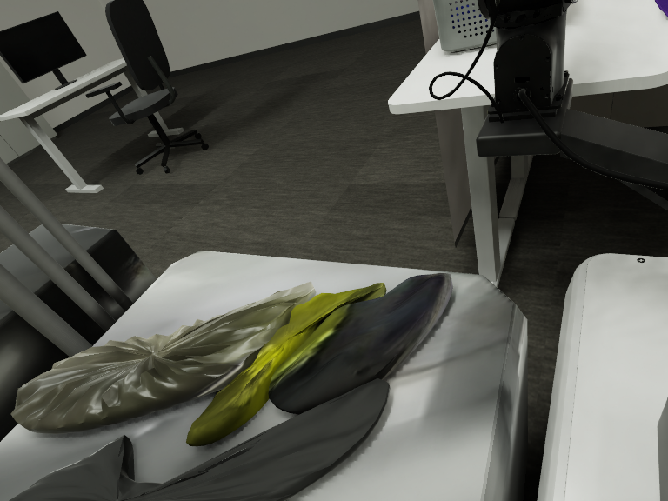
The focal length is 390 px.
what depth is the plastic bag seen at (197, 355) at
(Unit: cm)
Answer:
About 58.5 cm.
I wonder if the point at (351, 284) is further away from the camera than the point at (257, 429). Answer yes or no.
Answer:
Yes.
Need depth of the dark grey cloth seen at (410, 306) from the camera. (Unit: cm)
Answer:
About 52.9 cm.
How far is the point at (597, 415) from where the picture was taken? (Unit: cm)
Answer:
About 40.3 cm.
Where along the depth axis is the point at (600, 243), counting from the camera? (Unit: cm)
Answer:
About 128.0 cm.
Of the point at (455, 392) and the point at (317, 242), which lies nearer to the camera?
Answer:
The point at (455, 392).
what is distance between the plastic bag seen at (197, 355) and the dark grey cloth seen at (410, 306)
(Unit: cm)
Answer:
About 32.1 cm.
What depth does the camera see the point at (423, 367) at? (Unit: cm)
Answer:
About 50.7 cm.
